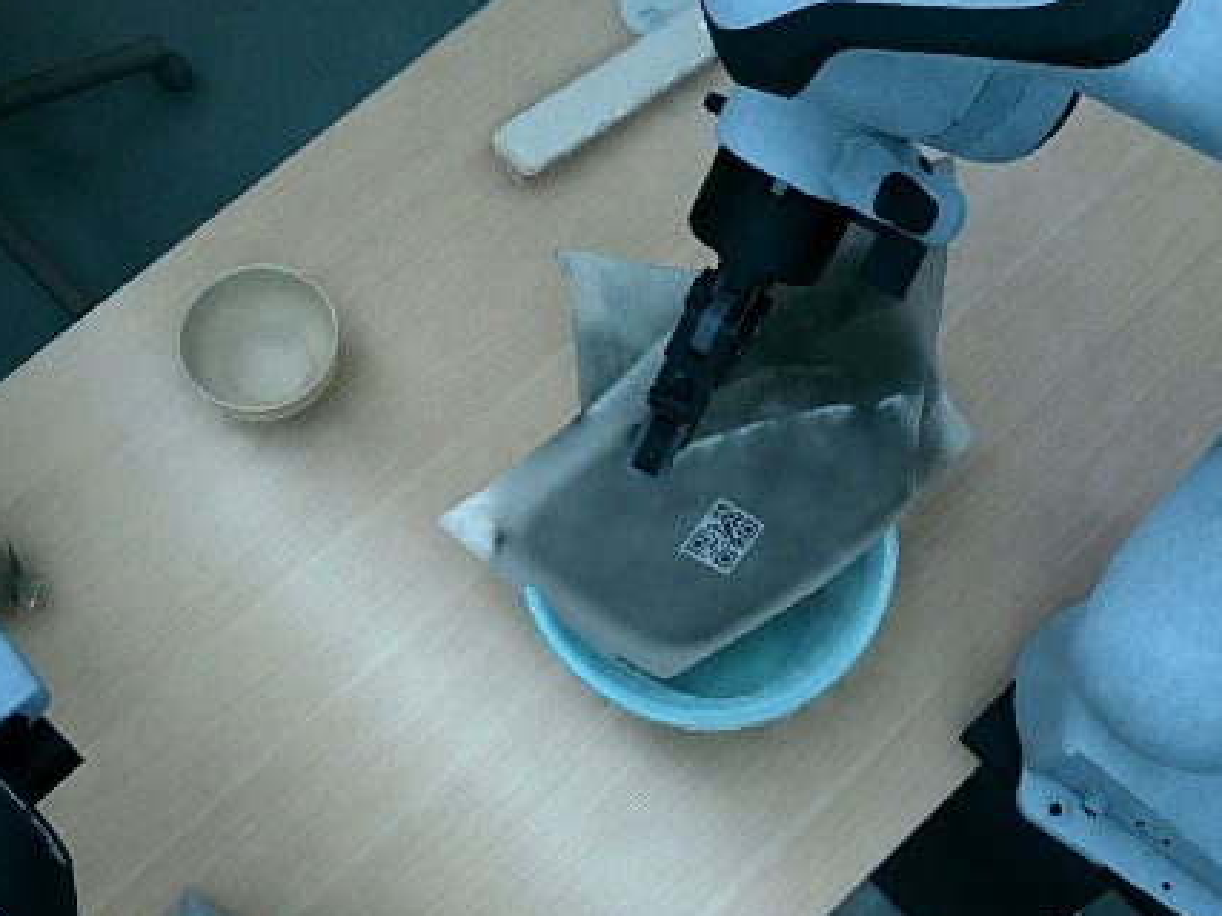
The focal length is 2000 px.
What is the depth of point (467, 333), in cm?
130.7
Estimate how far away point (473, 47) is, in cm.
138.2
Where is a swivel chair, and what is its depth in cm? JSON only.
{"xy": [144, 52], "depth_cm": 211.3}
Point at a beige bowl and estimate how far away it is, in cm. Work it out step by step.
Pixel: (293, 347)
Edges: (204, 397), (317, 284)
Span in the image = √((317 - 204)² + (397 - 284)²) = 160 px
True span ≈ 10.1 cm
Depth = focal length · true span / span in the image = 2000 · 10.1 / 160 = 126.2 cm
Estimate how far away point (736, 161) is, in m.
0.967
